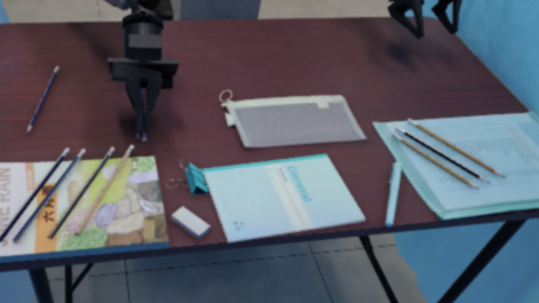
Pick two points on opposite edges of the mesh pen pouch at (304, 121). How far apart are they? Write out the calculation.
Physical size ≈ 23.0 cm
Edges: (226, 118), (357, 123)
Size in the image = √((357 − 226)² + (123 − 118)²) = 131 px
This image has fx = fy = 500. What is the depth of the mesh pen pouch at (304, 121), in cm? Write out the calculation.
Distance from the camera = focal length × physical size / size in the image = 500 × 23.0 / 131 = 87.8 cm
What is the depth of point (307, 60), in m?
1.005
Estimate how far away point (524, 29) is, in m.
0.943
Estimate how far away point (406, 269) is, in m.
1.615
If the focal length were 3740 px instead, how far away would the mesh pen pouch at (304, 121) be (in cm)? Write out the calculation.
Distance from the camera = focal length × physical size / size in the image = 3740 × 23.0 / 131 = 656.6 cm
